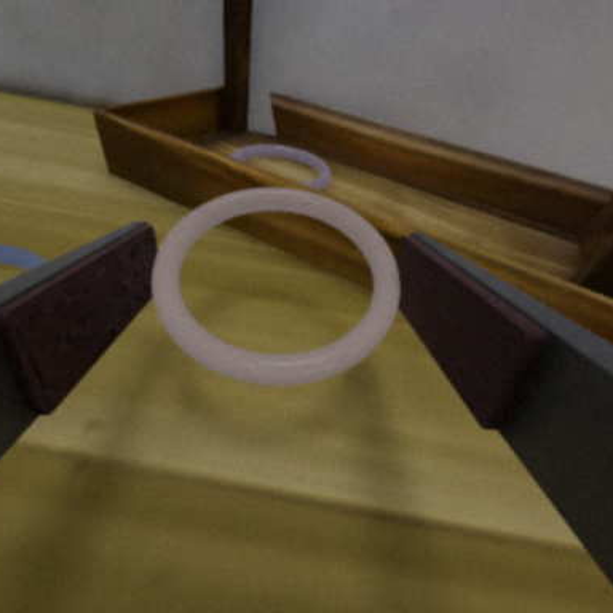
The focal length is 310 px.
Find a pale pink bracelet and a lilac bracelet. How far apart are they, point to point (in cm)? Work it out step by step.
Pale pink bracelet: at (189, 340), depth ≈ 7.5 cm
Lilac bracelet: at (296, 155), depth ≈ 24.1 cm
Offset in the image plane ≈ 12.8 cm
Depth offset = 24.1 − 7.5 = 16.6 cm
Distance = √(offset in the image plane² + depth offset²) = √(12.8² + 16.6²) = 21.0 cm
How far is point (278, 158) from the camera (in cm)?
24.4
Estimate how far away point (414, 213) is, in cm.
20.8
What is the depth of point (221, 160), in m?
0.154
